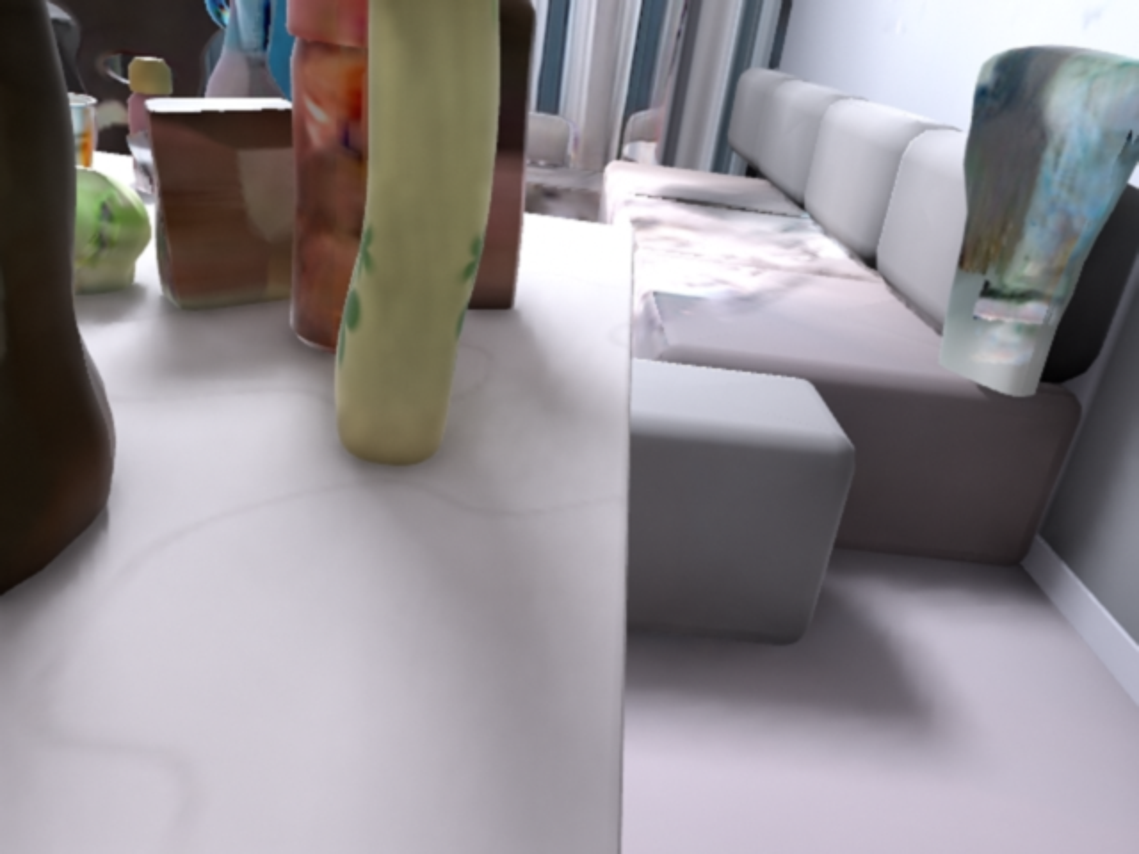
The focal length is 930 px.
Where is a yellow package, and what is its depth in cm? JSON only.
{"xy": [397, 294], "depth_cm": 37.6}
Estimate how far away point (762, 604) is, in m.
1.545
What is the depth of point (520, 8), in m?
0.558
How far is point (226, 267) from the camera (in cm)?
55.7
